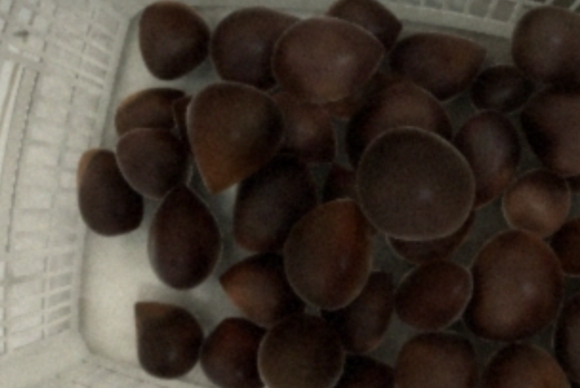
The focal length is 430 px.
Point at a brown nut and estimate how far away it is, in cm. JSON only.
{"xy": [235, 117], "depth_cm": 19.3}
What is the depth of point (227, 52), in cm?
23.4
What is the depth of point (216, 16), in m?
0.283
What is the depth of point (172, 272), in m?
0.232
